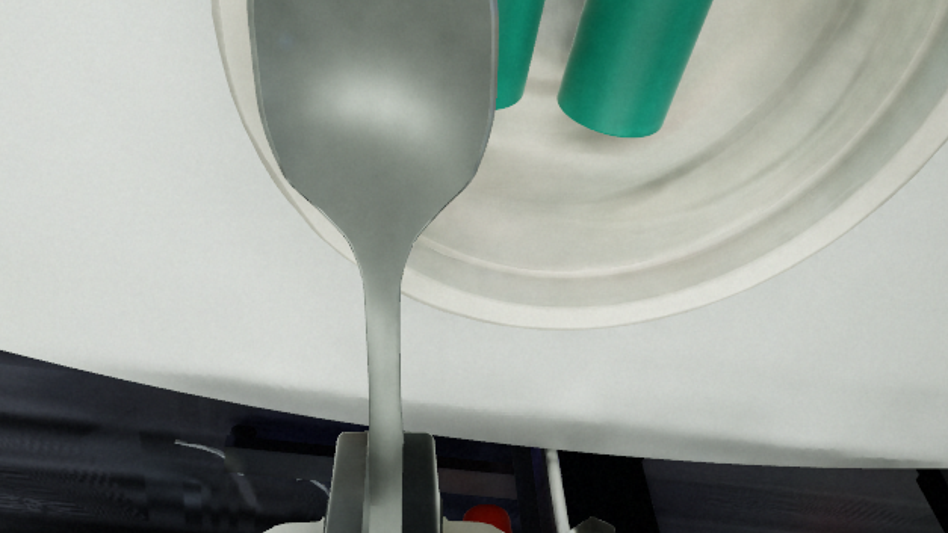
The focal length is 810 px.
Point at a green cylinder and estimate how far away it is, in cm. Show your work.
Location: (629, 77)
Edge pixels: (582, 8), (692, 52)
Size in pixels = sqrt((692 - 582)^2 + (52 - 8)^2) = 118 px
True size ≈ 2.8 cm
Depth = focal length * true size / size in pixels = 810 * 2.8 / 118 = 19.2 cm
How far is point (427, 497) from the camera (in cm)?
14.7
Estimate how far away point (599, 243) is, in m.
0.214
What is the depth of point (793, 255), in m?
0.195
